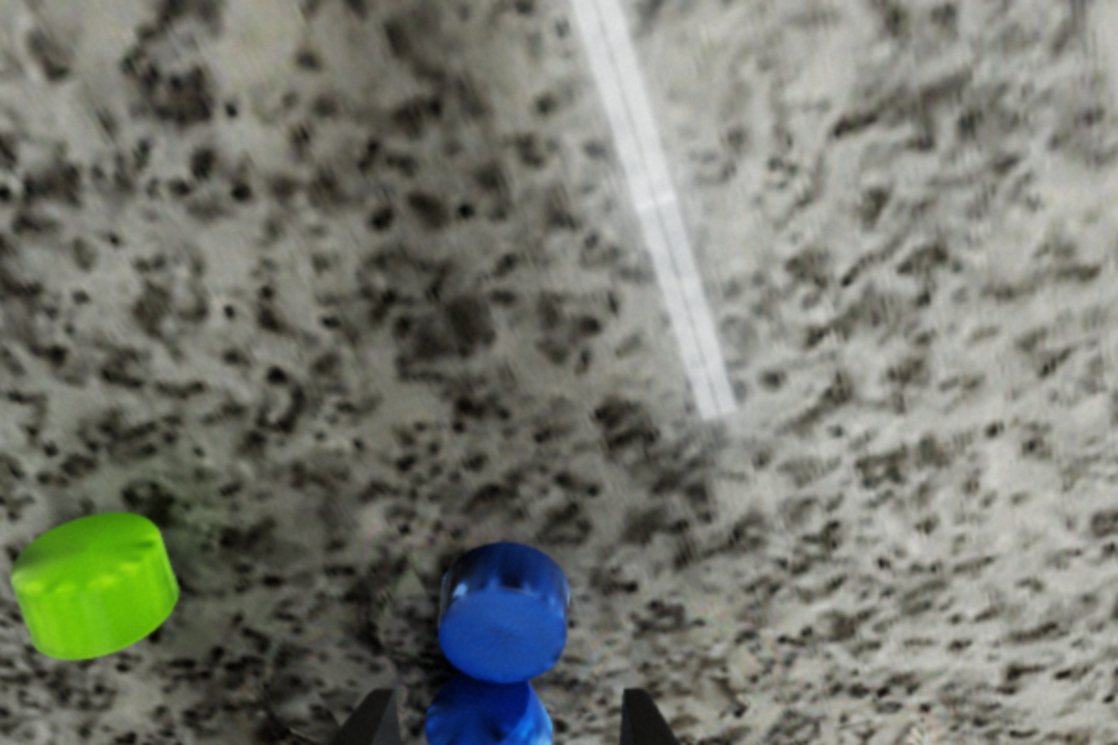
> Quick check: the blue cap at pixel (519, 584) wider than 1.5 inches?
No
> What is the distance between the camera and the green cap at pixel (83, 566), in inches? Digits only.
4.7
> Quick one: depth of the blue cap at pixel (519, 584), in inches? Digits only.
5.0
